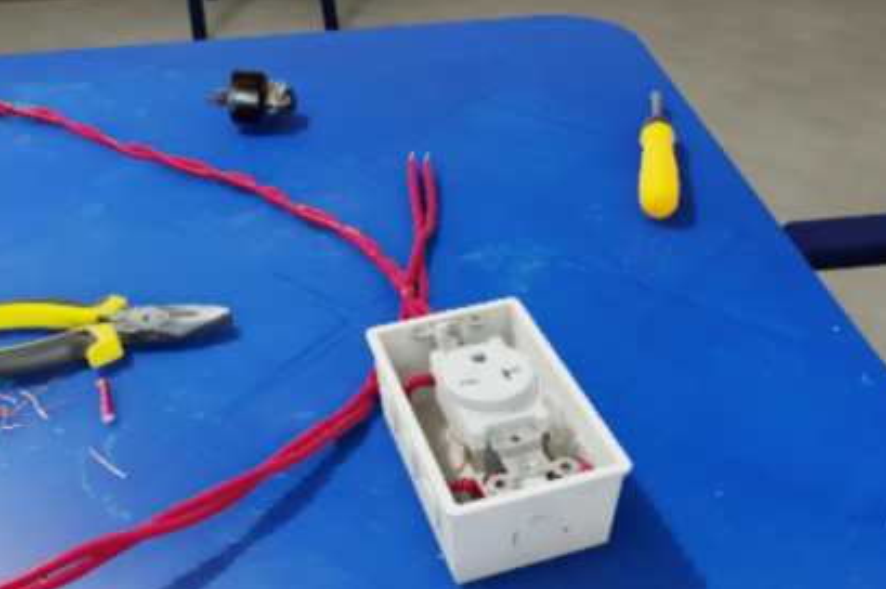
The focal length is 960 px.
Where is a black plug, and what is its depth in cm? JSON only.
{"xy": [256, 96], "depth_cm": 64.8}
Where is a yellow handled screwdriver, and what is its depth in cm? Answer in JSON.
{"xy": [661, 172], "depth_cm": 54.9}
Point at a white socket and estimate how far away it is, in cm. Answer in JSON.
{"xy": [503, 395], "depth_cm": 35.3}
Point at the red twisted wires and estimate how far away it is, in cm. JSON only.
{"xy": [291, 455], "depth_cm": 39.0}
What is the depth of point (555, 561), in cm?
36.1
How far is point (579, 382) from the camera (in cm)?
44.2
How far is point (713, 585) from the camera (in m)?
0.350
